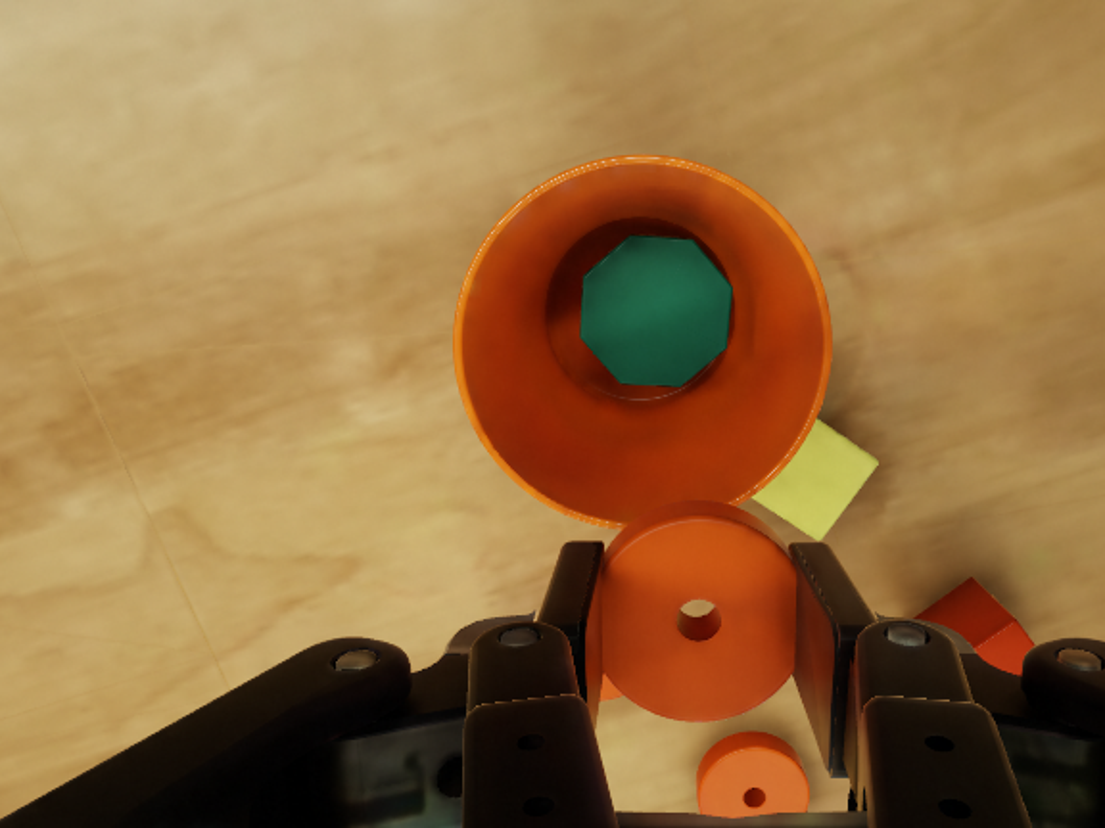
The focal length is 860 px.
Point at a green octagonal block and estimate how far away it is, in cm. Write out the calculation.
Pixel: (647, 284)
Opposite edges: (599, 360), (711, 262)
Size in the image = sqrt((711 - 599)**2 + (360 - 262)**2) = 149 px
Physical size ~ 3.7 cm
Depth = focal length * physical size / size in the image = 860 * 3.7 / 149 = 21.4 cm
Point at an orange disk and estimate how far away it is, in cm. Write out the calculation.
Pixel: (695, 535)
Opposite edges: (698, 500), (698, 722)
Size in the image = 722 - 500 = 222 px
Physical size ~ 3.8 cm
Depth = focal length * physical size / size in the image = 860 * 3.8 / 222 = 14.7 cm
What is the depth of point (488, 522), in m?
0.268
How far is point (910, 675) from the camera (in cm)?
9.5
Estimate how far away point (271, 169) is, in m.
0.244
